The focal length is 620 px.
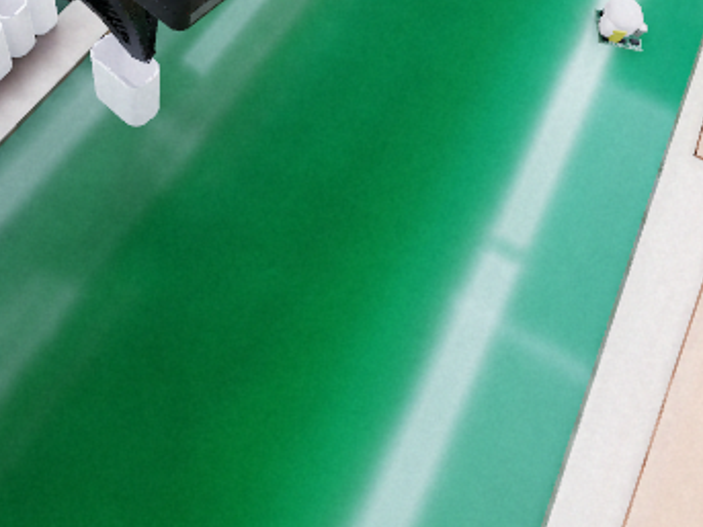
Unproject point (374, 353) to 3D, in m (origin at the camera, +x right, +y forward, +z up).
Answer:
(0.002, 0.416, -0.053)

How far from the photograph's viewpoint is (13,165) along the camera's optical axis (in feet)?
1.237

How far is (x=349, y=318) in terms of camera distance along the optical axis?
0.420 m

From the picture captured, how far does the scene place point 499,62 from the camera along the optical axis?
0.549 meters

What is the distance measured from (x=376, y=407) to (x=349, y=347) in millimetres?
37

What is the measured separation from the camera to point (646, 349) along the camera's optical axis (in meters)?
0.474

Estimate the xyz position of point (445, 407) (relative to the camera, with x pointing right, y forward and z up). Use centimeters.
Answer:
(4.2, 41.9, -8.2)

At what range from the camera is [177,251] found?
39.6cm

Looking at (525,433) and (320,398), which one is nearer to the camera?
(320,398)

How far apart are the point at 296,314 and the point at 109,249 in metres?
0.128

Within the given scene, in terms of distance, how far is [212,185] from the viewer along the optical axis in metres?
0.423

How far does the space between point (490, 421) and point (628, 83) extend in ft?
1.033

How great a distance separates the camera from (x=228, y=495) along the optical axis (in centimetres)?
35.5

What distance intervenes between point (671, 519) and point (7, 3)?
1.728 feet

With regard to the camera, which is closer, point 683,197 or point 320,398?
point 320,398

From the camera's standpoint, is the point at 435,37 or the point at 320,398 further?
the point at 435,37

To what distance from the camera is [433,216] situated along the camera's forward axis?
470 millimetres

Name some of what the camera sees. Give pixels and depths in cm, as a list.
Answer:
- white plastic case (134, 89): 33.6 cm
